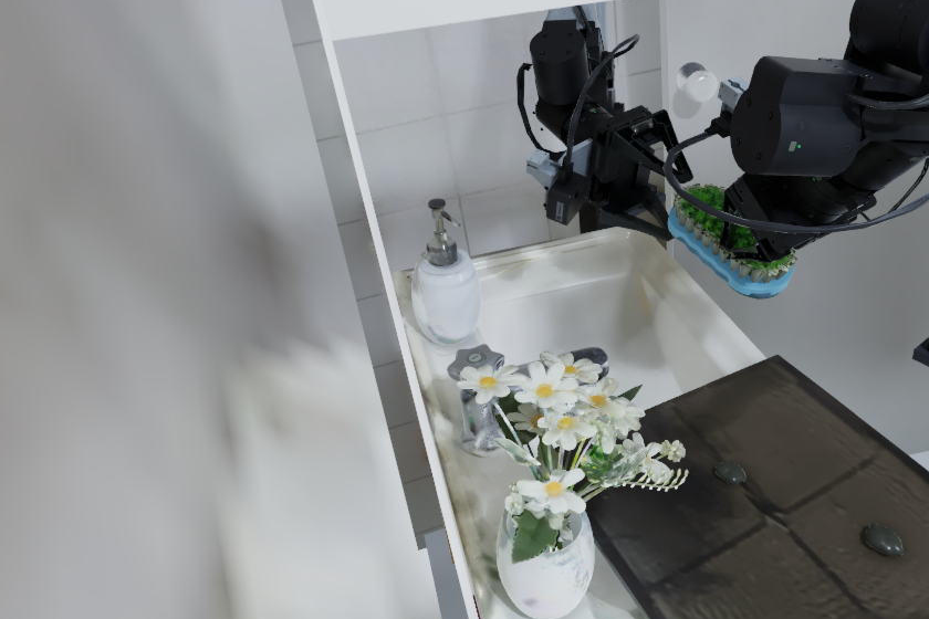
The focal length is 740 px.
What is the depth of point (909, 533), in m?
0.557
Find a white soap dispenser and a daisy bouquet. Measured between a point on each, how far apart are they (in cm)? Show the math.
White soap dispenser: pixel (444, 285), depth ≈ 75.0 cm
Daisy bouquet: pixel (575, 423), depth ≈ 48.4 cm
Difference in the image plane ≈ 13.8 cm
Depth difference = 75.0 − 48.4 = 26.6 cm
Total distance = √(difference in the image plane² + depth difference²) = √(13.8² + 26.6²) = 30.0 cm
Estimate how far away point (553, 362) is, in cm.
51.6
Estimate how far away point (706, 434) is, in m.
0.650
